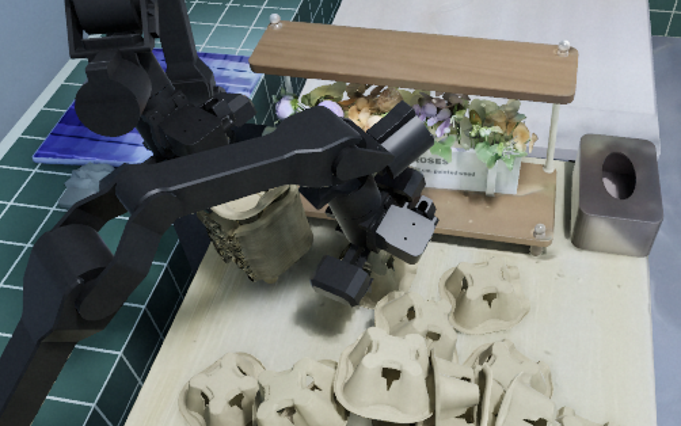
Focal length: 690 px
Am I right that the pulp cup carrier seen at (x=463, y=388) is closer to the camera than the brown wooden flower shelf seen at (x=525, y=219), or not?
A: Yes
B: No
A

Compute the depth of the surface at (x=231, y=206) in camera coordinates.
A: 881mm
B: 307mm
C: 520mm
A

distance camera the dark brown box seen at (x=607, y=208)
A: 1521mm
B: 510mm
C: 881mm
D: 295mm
C

